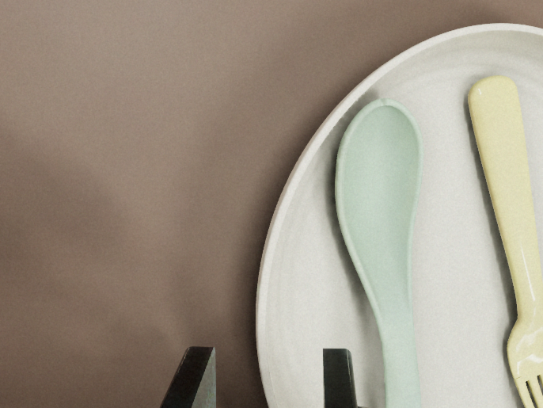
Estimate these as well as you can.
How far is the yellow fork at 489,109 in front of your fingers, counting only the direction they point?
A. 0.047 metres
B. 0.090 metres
B.
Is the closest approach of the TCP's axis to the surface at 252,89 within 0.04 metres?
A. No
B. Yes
A.
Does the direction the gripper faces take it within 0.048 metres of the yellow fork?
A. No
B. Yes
A.
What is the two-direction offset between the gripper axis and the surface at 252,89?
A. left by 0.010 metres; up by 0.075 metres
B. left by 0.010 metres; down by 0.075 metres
A.
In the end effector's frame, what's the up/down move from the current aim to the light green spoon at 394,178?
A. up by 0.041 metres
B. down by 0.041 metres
A.
